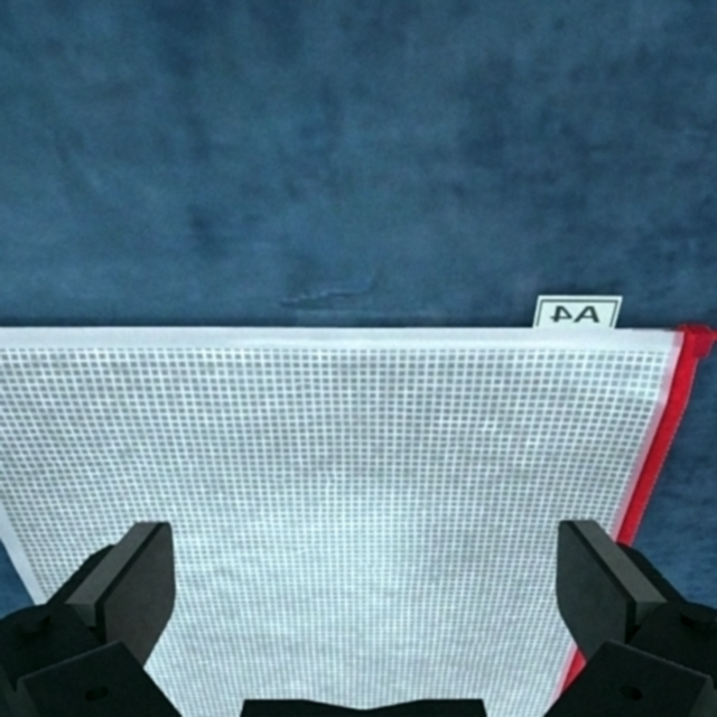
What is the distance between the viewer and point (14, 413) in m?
0.219

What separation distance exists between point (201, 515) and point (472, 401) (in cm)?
11.5

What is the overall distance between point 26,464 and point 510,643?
0.223m

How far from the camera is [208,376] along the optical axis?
210mm

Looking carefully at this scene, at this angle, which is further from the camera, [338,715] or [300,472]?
[300,472]

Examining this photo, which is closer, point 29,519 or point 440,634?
point 29,519

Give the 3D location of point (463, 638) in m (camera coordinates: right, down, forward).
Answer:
(0.048, 0.129, 0.297)

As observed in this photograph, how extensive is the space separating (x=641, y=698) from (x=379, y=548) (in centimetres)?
19.2

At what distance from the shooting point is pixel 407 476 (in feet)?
0.774

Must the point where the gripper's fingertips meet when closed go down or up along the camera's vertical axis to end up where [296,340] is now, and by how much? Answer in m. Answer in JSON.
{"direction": "up", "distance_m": 0.050}

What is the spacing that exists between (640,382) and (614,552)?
3.95 inches

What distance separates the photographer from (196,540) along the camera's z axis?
0.257 meters

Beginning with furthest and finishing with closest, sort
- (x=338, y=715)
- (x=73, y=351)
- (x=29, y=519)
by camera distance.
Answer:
(x=29, y=519)
(x=73, y=351)
(x=338, y=715)

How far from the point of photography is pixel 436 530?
254 mm

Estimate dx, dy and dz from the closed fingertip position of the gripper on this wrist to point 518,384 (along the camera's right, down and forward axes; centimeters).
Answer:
(5.1, -3.6, 6.1)

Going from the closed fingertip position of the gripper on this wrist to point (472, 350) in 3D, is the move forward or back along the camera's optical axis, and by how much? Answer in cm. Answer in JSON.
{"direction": "forward", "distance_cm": 5.4}

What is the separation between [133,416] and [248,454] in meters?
0.041

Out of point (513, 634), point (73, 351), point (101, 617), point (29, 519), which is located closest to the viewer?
point (101, 617)

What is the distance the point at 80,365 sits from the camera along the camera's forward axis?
0.207 m

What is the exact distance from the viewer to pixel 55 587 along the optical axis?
274mm

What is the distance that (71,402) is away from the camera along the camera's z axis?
0.708 ft

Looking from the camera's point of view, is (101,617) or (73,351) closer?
(101,617)

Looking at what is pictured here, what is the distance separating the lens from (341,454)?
229mm

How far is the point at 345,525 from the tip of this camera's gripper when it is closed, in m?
0.105

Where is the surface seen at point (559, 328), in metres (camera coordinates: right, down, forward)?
(0.063, -0.009, 0.200)

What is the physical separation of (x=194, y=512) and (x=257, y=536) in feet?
0.088

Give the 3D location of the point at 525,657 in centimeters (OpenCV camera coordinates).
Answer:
(8.0, 14.2, 30.5)
